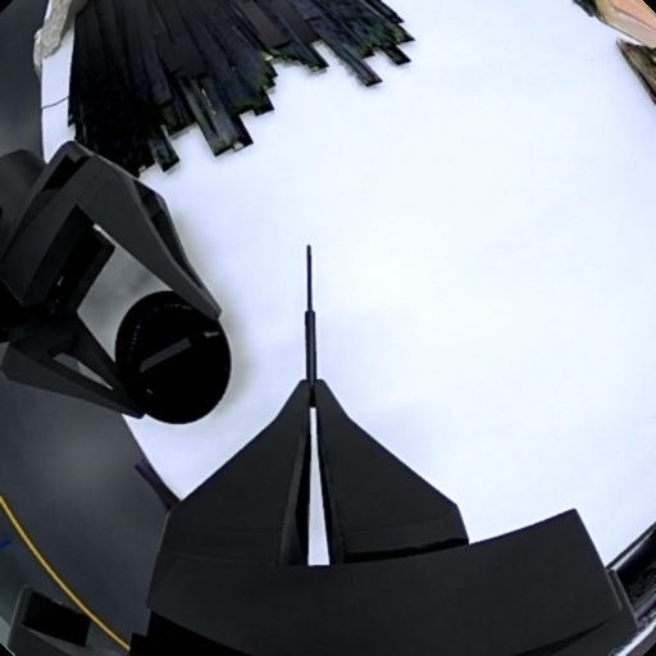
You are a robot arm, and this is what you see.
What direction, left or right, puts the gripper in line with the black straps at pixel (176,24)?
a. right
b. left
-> b
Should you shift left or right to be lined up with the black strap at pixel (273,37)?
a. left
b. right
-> a
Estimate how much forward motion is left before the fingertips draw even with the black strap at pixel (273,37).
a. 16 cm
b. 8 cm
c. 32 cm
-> a
